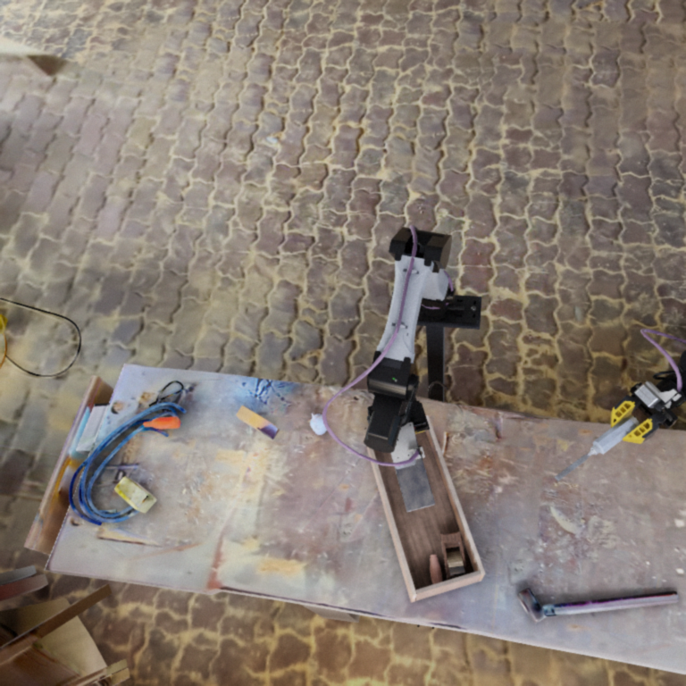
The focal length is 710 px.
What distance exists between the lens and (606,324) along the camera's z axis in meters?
2.39

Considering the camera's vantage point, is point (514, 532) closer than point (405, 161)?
Yes

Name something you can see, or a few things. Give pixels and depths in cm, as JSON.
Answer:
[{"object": "hammer", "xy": [632, 601], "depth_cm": 133.0}, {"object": "wooden hand plane", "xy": [456, 559], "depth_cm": 137.0}, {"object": "blue cable coil", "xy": [147, 499], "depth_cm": 151.3}, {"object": "sharpening stone", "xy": [421, 495], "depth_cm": 139.7}, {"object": "chisel", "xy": [611, 441], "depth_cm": 139.1}]

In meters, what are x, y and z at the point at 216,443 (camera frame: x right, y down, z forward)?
(-0.284, 0.226, 1.594)

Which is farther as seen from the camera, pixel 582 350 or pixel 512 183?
pixel 512 183

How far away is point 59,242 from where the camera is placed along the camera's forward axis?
2.82m

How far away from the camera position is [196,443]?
63.02 inches

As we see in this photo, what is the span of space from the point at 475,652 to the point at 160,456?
1049 millimetres

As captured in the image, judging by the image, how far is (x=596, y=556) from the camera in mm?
1389

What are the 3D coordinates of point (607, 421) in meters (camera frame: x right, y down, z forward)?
(0.837, 0.247, 2.241)

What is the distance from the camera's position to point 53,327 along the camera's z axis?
2.63m

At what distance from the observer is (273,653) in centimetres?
202.4

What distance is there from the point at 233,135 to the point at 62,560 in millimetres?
1983

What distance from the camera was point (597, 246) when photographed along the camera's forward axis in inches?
100.23

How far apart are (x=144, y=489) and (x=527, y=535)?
2.680 feet

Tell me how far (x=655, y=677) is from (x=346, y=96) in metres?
2.38

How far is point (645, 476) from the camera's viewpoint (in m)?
1.44

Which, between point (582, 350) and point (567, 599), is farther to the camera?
point (582, 350)
